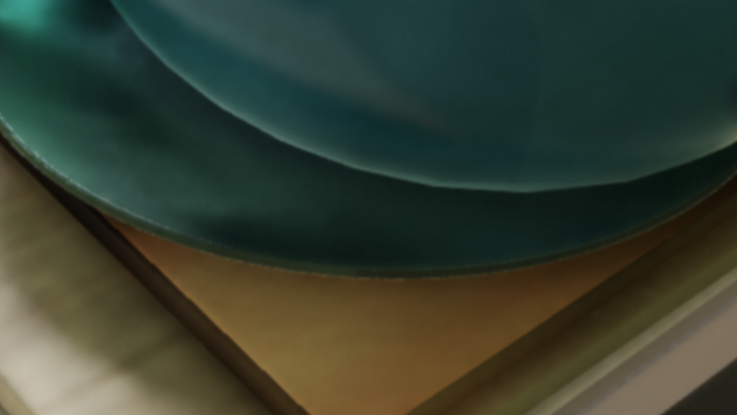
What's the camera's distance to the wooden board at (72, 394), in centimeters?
34.2 cm
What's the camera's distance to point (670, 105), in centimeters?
33.1 cm
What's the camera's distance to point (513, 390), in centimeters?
35.5 cm
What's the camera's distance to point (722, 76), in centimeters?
33.2 cm
